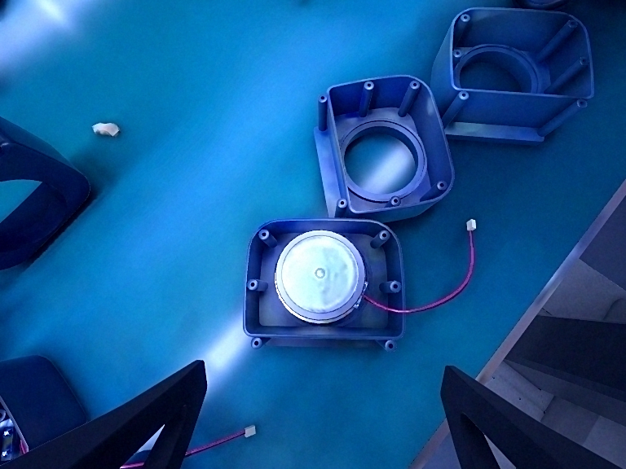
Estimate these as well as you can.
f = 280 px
Which has the lower depth value, pixel 8,425 or the small white scrap at 104,129?
pixel 8,425
Which has the lower depth value, the speaker driver at 319,279 or pixel 594,315?
speaker driver at 319,279
Which has the lower depth value, pixel 449,277 or pixel 589,306?
pixel 449,277
